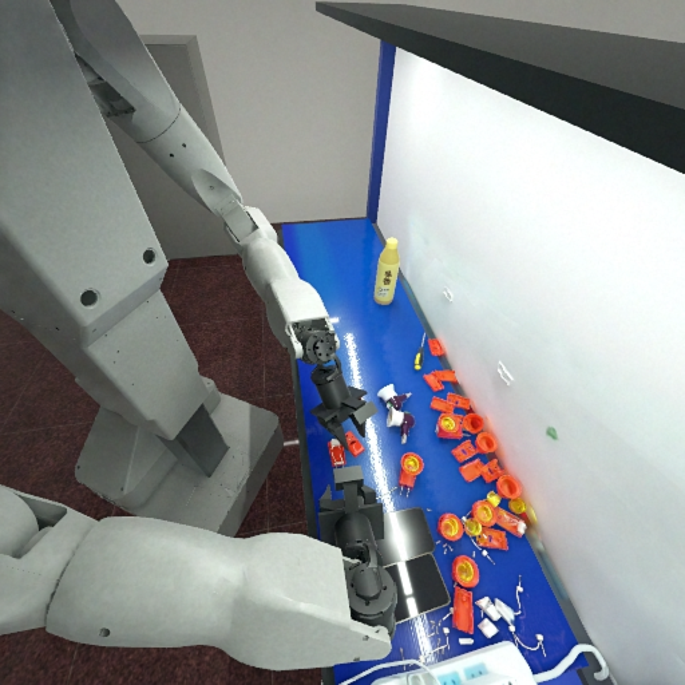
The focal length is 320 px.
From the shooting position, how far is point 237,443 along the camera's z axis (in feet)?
3.98

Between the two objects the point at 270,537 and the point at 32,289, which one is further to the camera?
the point at 32,289

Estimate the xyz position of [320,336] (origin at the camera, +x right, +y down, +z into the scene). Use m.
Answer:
(-0.039, -0.011, 0.564)

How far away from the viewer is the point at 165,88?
1.821ft

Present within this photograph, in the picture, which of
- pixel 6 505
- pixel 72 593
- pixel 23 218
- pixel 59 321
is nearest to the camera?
pixel 72 593

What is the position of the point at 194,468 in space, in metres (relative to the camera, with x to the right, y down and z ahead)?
(-0.519, 0.444, 1.114)

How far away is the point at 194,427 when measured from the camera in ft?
3.12

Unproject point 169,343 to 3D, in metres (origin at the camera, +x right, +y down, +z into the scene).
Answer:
(-0.399, 0.002, 0.731)

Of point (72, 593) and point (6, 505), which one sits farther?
point (6, 505)

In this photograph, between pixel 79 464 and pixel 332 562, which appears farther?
pixel 79 464

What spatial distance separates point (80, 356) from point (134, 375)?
10.3cm

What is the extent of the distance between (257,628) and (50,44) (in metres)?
0.66

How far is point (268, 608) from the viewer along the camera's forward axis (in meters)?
0.31

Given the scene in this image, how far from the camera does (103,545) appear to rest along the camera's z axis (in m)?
0.30

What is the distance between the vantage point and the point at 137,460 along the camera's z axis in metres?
1.00

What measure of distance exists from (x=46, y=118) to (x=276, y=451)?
3.954 ft

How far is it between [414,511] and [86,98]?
0.80 meters

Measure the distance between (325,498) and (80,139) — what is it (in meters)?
0.61

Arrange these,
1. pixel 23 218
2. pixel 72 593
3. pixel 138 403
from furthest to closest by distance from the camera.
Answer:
pixel 138 403 → pixel 23 218 → pixel 72 593

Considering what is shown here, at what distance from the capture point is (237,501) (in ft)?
3.60

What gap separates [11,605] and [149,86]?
2.302ft

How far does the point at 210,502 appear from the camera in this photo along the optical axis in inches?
42.15

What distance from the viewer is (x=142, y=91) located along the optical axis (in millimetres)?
521
